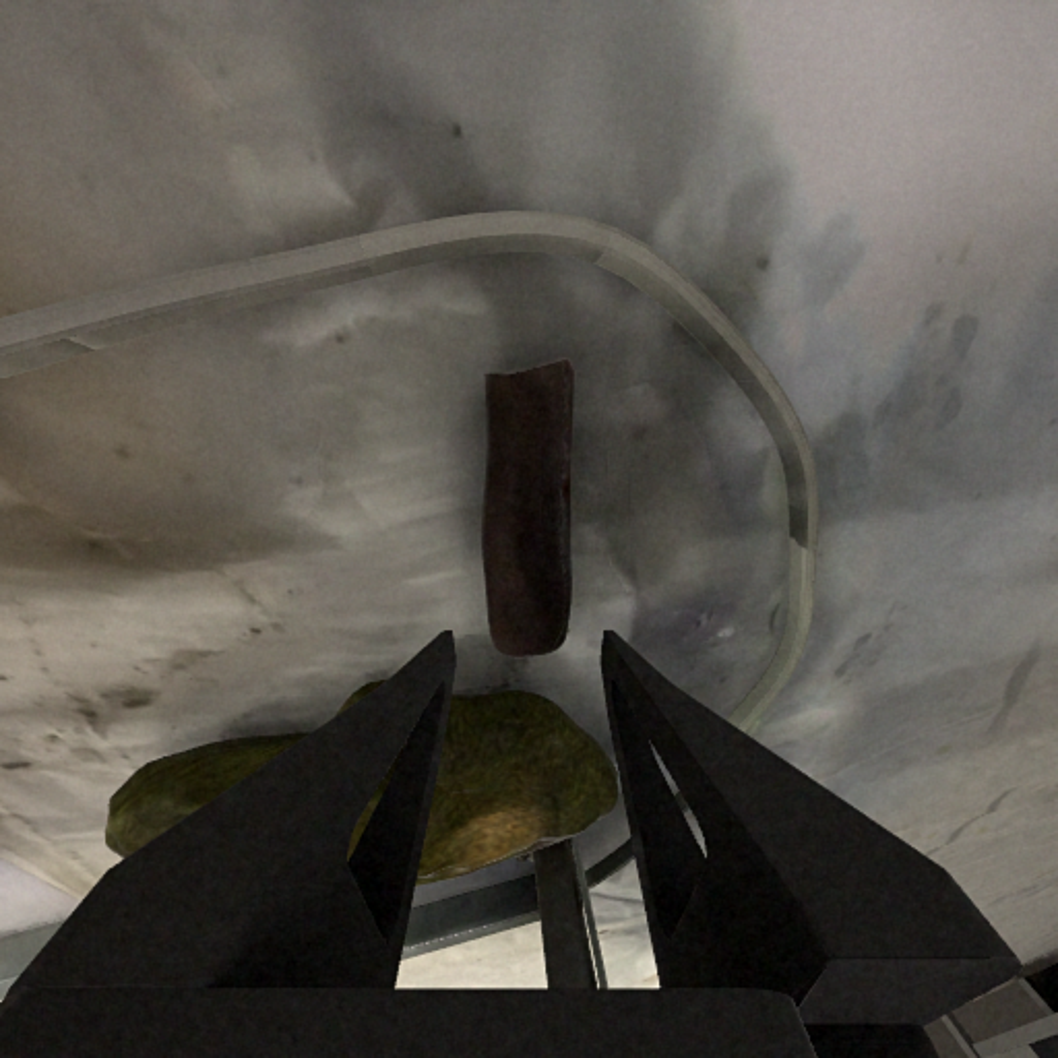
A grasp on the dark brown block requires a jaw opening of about 2.8 cm.
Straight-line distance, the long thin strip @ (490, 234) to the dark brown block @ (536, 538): 7.7 cm.
